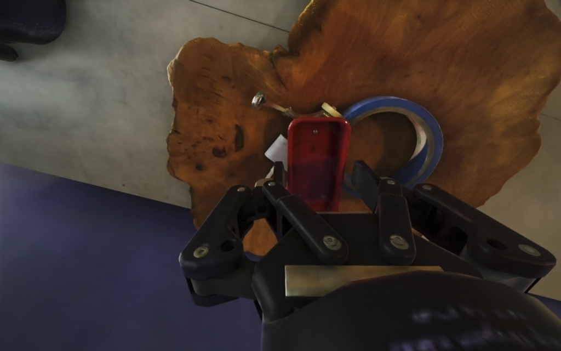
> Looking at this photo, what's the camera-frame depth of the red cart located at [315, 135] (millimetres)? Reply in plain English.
Close to 169 mm.
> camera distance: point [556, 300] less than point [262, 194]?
nope
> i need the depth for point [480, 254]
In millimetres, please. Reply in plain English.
Looks like 76 mm.
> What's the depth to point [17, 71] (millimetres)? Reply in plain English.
196 mm or so.
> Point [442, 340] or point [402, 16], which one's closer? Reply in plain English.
Point [442, 340], by the look of it.
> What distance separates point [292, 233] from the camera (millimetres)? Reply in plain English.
I'd say 86 mm.
